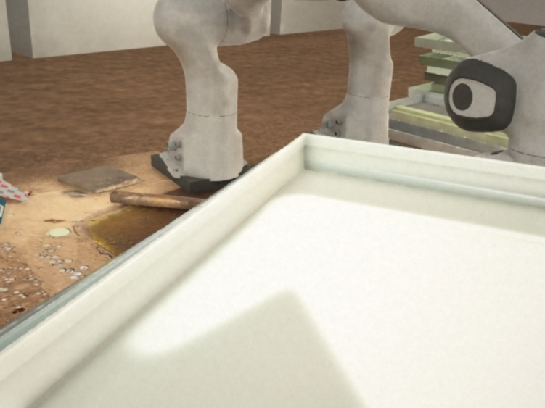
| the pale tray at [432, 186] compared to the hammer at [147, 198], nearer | the pale tray |
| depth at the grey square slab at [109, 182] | 129.6 cm |
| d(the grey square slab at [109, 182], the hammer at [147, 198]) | 13.6 cm |
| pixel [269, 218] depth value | 39.2 cm |
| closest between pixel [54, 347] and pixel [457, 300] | pixel [54, 347] |
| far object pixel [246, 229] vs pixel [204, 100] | pixel [204, 100] |
